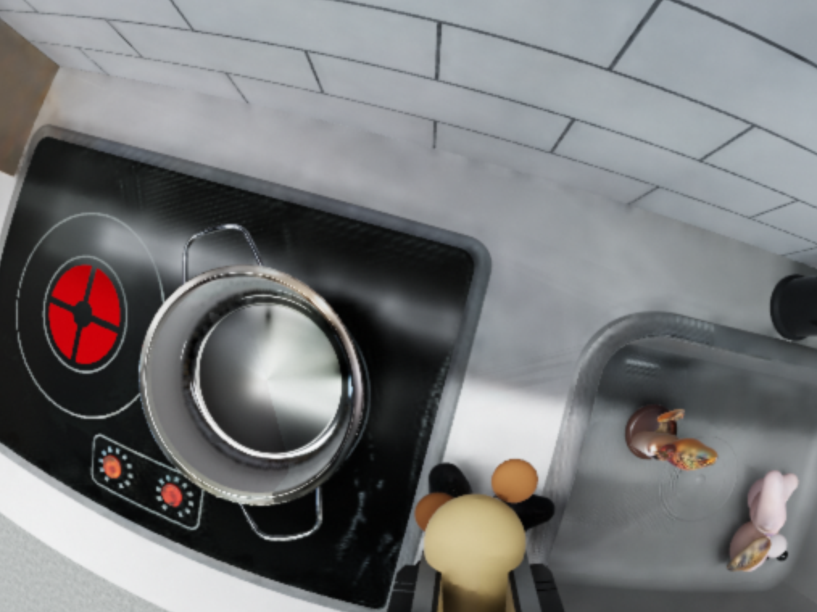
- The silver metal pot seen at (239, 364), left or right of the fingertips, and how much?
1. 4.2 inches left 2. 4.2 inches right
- 1
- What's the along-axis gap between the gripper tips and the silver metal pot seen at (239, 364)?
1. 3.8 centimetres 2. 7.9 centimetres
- 2
